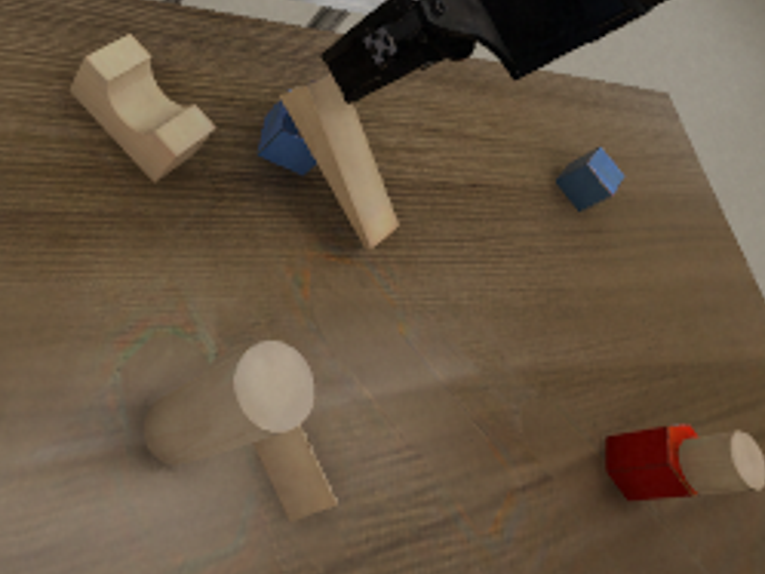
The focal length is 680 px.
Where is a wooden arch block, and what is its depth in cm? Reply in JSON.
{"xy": [112, 90], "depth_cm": 31.4}
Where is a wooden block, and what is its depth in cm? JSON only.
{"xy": [324, 112], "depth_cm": 34.0}
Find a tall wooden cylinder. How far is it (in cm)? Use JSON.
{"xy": [244, 415], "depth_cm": 21.1}
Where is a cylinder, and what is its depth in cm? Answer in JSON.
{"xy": [714, 471], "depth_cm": 35.8}
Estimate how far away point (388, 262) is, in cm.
38.7
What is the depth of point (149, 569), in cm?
26.1
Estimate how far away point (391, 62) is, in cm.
24.9
